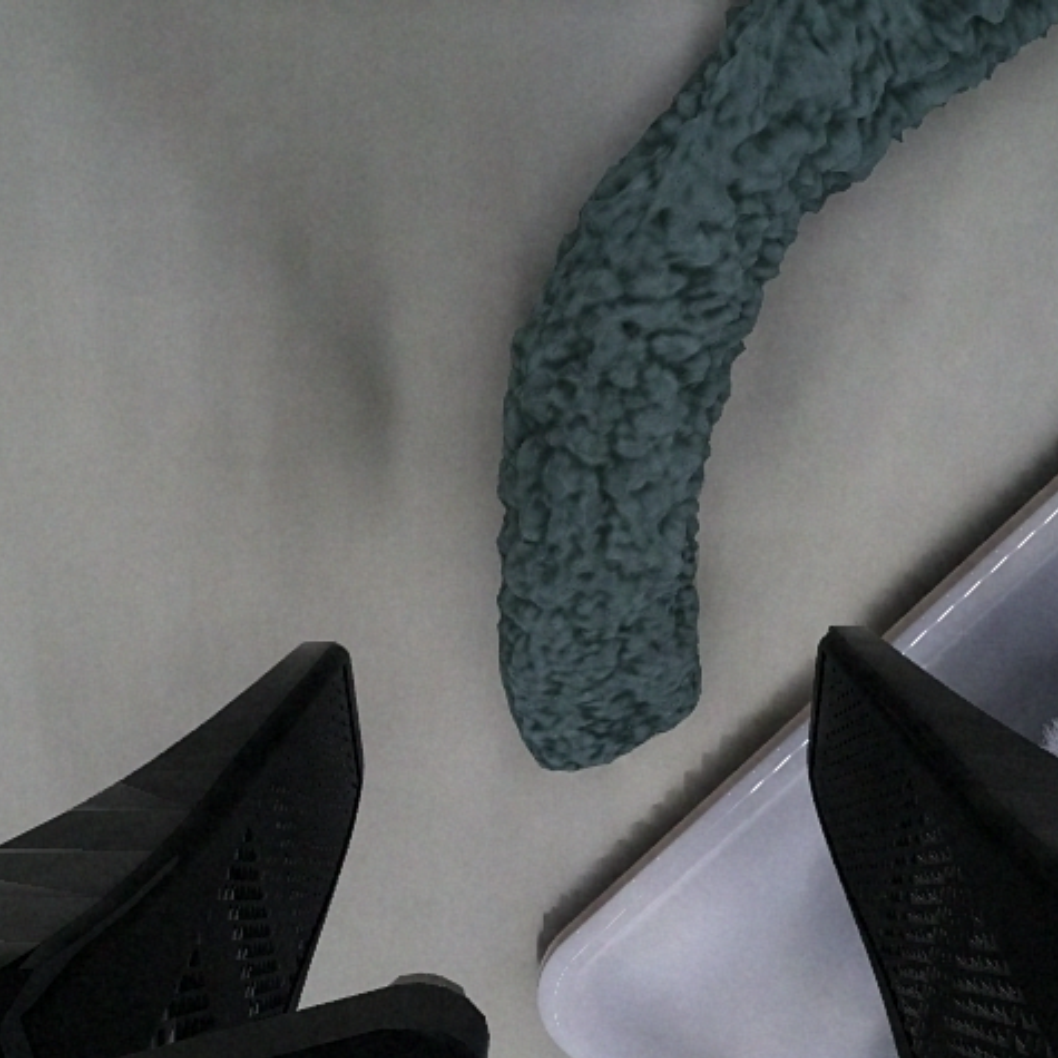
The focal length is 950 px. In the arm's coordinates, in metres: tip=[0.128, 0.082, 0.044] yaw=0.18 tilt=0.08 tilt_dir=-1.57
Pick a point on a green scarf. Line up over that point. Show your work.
Green scarf: pixel (860, 81)
Where the gripper would land: (583, 587)
Offset right in the picture ≈ 0.037 m
Offset up in the picture ≈ 0.069 m
Picture right, in the arm's axes = (cos(yaw), sin(yaw)) = (cos(0.18), sin(0.18)) = (0.984, 0.179)
Picture up, in the arm's axes = (-sin(yaw), cos(yaw)) = (-0.179, 0.984)
Move = offset right × picture right + offset up × picture up = 0.037 × (0.984, 0.179) + 0.069 × (-0.179, 0.984) = (0.024, 0.075) m
Target = tip + move = (0.128, 0.082) + (0.024, 0.075) = (0.152, 0.157) m
Length of the move = √(0.024² + 0.075²) = 0.079 m
Lined up before the move (within 0.02 m)? 0.079 ≥ 0.02, so no
